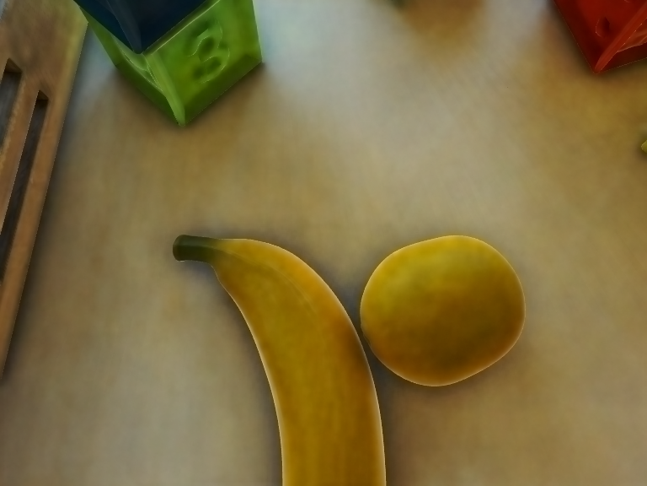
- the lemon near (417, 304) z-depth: 0.164 m.
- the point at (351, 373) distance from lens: 0.173 m.
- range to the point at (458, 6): 0.260 m.
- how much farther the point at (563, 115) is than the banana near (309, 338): 0.067 m.
